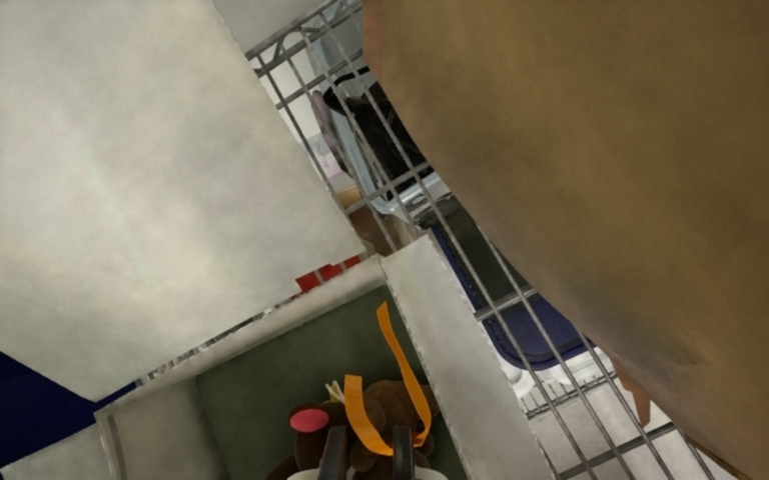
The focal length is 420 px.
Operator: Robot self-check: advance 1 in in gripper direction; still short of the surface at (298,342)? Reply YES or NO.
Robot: YES
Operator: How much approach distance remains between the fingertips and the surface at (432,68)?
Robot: 2.4 in
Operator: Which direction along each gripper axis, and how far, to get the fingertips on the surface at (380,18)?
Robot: 0.2 in to the right, 8.4 in up, 3.6 in forward
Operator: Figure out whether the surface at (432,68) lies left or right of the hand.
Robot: right
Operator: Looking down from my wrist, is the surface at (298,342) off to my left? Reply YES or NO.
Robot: YES
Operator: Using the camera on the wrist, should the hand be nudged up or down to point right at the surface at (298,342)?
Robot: up
